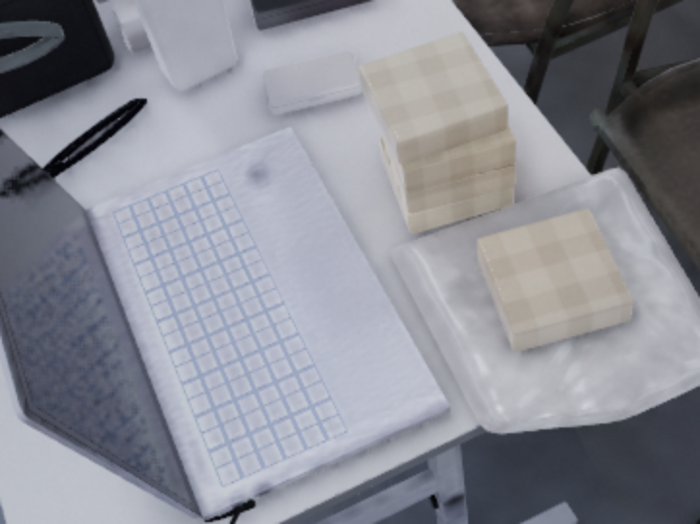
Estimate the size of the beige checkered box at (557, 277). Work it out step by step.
Physical size: about 10.3 cm
Edges: (491, 296), (614, 262)
Size in the image = sqrt((614 - 491)^2 + (296 - 262)^2) = 128 px
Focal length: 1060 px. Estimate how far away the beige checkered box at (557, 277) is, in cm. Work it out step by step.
Depth = focal length * physical size / size in the image = 1060 * 10.3 / 128 = 85.3 cm
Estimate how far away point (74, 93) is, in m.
1.136
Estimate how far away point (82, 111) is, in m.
1.120
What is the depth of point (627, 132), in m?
1.349
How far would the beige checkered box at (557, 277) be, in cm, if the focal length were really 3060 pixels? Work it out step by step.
Depth = focal length * physical size / size in the image = 3060 * 10.3 / 128 = 246.2 cm
